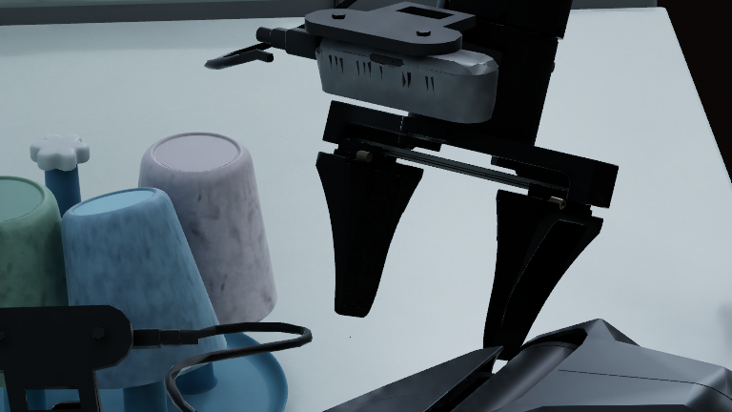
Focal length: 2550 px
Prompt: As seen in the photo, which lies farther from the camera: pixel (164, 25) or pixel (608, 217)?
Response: pixel (164, 25)

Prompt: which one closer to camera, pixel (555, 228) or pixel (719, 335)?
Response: pixel (555, 228)

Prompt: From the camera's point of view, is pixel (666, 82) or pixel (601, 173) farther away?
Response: pixel (666, 82)

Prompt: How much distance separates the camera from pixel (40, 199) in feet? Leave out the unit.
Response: 4.1

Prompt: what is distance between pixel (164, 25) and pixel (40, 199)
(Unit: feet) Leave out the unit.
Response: 1.9

